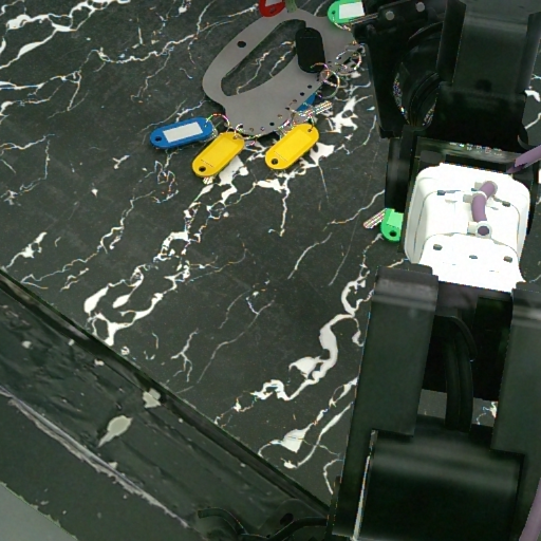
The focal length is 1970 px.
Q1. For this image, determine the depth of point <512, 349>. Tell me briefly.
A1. The estimated depth of point <512, 349> from the camera is 2.9 feet.

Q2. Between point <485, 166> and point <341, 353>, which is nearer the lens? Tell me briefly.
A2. Of point <485, 166> and point <341, 353>, the one nearer the lens is point <485, 166>.

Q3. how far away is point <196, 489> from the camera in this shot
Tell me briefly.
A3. Point <196, 489> is at a depth of 4.4 feet.

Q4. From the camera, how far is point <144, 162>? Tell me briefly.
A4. Point <144, 162> sits 4.9 feet from the camera.

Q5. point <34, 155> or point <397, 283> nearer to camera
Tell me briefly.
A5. Between point <34, 155> and point <397, 283>, the lens is nearest to point <397, 283>.

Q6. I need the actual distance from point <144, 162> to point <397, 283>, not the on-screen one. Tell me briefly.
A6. The distance separating point <144, 162> and point <397, 283> is roughly 2.0 feet.

